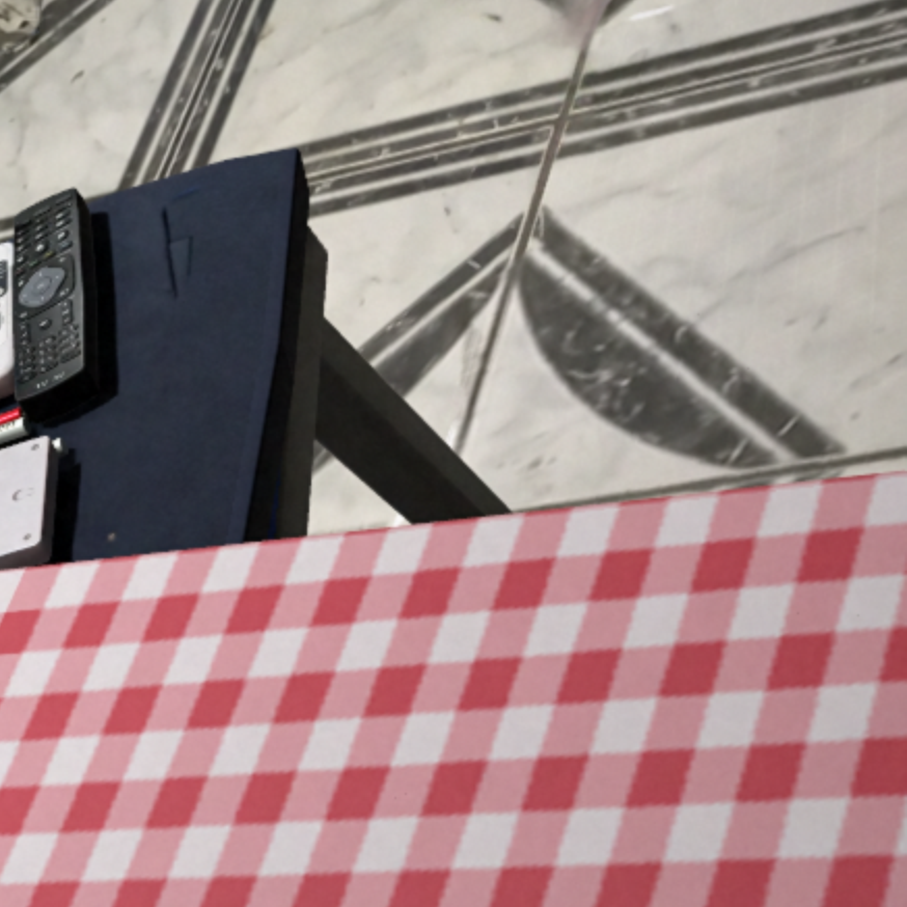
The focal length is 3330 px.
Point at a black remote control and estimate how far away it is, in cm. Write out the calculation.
Pixel: (63, 328)
Edge pixels: (12, 306), (97, 304)
Size in the image = √((97 − 12)² + (306 − 304)²) = 85 px
Physical size ≈ 4.9 cm
Depth = focal length × physical size / size in the image = 3330 × 4.9 / 85 = 192.0 cm
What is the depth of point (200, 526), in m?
1.676
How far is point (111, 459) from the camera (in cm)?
175.9
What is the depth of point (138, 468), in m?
1.741
